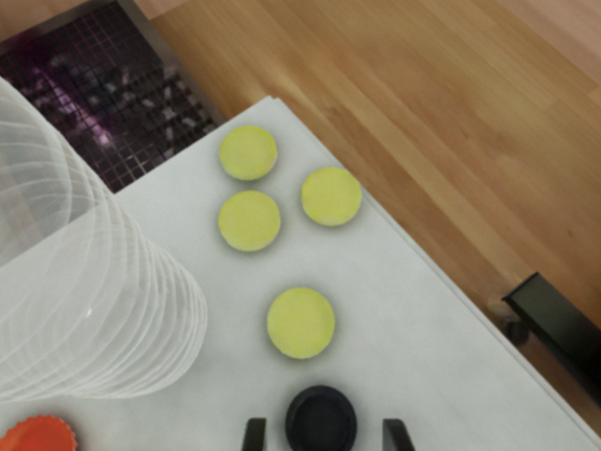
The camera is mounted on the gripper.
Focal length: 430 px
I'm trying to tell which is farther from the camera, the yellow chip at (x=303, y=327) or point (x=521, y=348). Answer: Point (x=521, y=348)
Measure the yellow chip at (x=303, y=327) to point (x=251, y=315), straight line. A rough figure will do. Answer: ~3 centimetres
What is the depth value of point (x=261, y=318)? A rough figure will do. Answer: ~22 centimetres
